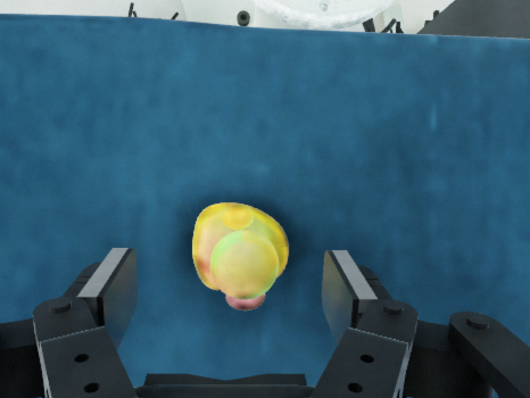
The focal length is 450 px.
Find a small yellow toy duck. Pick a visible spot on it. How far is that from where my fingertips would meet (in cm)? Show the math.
Where the fingertips would meet: at (230, 276), depth ≈ 15.5 cm
Small yellow toy duck: at (242, 272), depth ≈ 14.6 cm
Ahead = object depth - fingertip depth = 14.6 - 15.5 = -0.9 cm
Right of the fingertips ≈ 0.4 cm
Down from the fingertips ≈ -0.3 cm
Straight-line distance = √(ahead² + right² + down²) = √((-0.9)² + 0.4² + (-0.3)²) = 1.0 cm
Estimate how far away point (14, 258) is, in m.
0.183
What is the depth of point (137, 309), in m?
0.184
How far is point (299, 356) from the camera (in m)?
0.187
